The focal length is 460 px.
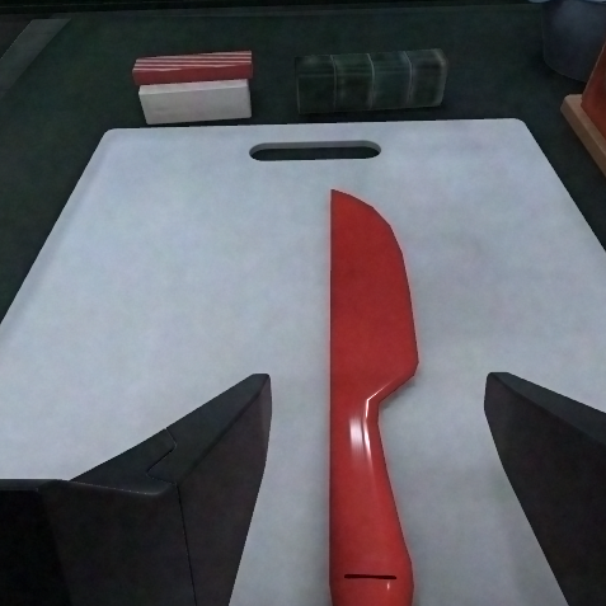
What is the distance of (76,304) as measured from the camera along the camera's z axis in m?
0.209

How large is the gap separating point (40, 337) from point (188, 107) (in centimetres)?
19.5

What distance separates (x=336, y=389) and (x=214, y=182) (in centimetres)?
15.6

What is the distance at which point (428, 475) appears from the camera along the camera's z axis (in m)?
0.152

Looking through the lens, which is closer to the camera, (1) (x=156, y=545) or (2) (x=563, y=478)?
(1) (x=156, y=545)

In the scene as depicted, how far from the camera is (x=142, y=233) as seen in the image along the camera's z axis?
24.0cm

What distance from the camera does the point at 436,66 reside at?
12.02 inches

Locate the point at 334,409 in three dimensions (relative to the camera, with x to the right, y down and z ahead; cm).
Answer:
(1.1, 3.8, 16.3)

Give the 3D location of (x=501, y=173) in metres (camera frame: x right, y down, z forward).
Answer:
(0.115, -0.075, 0.265)

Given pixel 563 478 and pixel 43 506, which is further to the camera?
pixel 563 478

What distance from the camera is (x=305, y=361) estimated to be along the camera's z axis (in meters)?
0.184

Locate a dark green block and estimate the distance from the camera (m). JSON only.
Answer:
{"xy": [427, 73], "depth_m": 0.306}

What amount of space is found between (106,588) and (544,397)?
0.078 metres

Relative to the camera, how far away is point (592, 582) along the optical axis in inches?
2.69

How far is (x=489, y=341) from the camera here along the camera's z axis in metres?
0.187

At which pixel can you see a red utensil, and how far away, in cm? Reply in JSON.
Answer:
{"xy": [380, 278], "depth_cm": 20.5}

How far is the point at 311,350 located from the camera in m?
0.187

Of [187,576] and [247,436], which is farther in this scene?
[247,436]

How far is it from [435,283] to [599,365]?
7.2 centimetres
